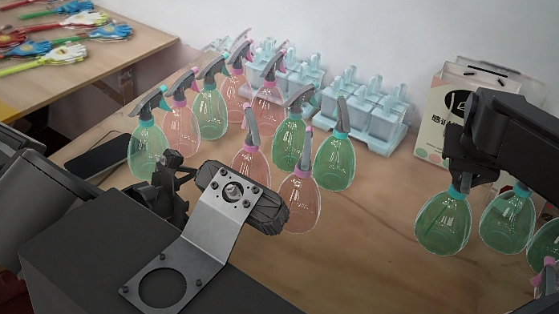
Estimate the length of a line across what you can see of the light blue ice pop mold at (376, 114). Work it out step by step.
True size: about 22.8 cm
Endpoints: (321, 90), (407, 128)
Size in the image = sqrt((407 - 321)^2 + (128 - 90)^2) = 94 px
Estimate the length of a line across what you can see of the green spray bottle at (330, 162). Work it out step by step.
True size: about 8.3 cm
Endpoints: (314, 160), (355, 166)
Size in the image = sqrt((355 - 314)^2 + (166 - 160)^2) = 41 px
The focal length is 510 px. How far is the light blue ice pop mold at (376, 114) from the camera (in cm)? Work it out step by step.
Depth = focal length * true size / size in the image = 510 * 22.8 / 94 = 123.7 cm
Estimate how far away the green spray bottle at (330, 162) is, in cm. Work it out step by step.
Depth = focal length * true size / size in the image = 510 * 8.3 / 41 = 103.2 cm
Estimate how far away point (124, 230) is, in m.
0.477
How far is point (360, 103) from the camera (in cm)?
118.0
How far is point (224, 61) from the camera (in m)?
1.135
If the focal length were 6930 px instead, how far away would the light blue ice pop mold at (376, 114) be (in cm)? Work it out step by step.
Depth = focal length * true size / size in the image = 6930 * 22.8 / 94 = 1680.9 cm
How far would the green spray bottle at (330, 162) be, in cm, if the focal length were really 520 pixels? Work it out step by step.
Depth = focal length * true size / size in the image = 520 * 8.3 / 41 = 105.3 cm
